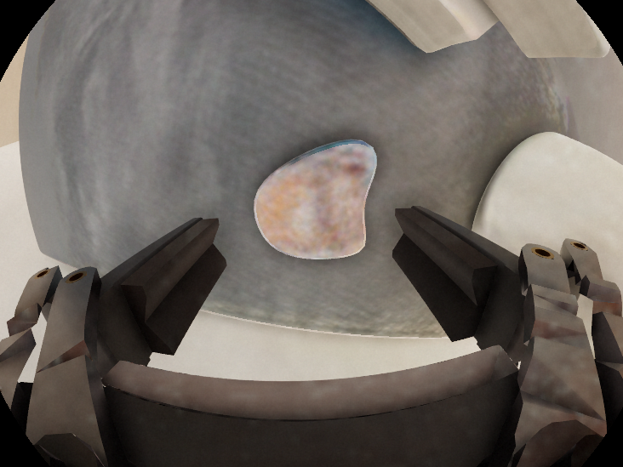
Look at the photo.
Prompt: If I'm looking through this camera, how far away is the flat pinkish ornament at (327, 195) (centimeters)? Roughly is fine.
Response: It's roughly 11 cm from the lens.

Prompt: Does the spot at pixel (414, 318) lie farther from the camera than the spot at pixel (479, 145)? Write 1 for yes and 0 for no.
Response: 1

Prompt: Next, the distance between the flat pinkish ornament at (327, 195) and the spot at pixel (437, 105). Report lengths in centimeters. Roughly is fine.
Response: Somewhere around 7 cm.

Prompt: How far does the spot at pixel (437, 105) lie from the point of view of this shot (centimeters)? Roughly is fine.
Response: Maybe 9 cm.

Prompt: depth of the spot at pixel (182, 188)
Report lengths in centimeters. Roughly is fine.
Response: Roughly 11 cm from the viewpoint.

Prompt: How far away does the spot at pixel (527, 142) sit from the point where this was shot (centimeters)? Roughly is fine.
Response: The spot at pixel (527, 142) sits about 9 cm away.

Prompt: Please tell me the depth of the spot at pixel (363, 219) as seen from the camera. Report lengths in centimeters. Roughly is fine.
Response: 12 cm, roughly.

